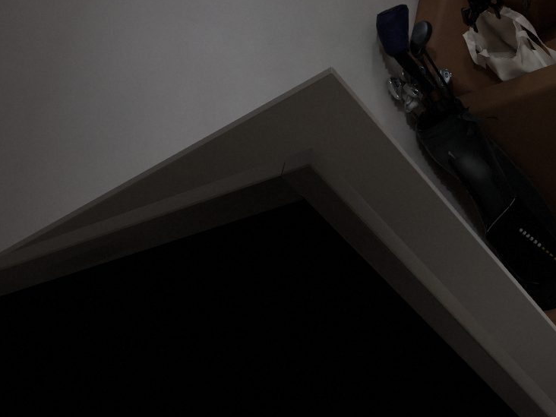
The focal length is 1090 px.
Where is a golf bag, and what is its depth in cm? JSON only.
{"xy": [478, 168], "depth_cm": 363.5}
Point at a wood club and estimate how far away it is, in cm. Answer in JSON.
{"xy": [420, 39], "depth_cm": 352.5}
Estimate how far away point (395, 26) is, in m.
3.532
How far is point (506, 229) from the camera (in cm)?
367.6
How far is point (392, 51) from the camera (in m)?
3.514
